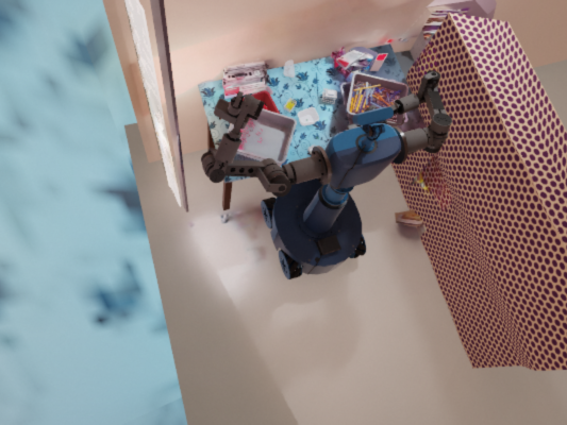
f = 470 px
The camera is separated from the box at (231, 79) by 2.4m.
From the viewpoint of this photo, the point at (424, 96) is 2.2m away.
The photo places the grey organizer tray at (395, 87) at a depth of 2.4m.
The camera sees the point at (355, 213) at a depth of 2.8m.
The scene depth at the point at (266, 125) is 2.3m.
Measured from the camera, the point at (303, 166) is 1.9m away.
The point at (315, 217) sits 2.6m from the camera.
